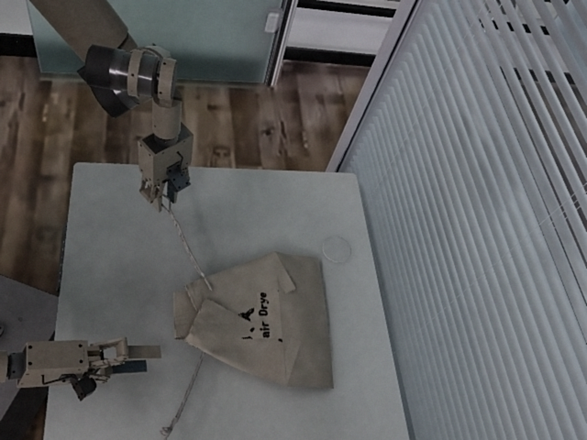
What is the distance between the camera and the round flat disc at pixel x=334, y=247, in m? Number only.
1.183

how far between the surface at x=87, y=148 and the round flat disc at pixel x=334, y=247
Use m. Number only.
1.295

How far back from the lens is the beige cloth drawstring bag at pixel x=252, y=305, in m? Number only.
1.032

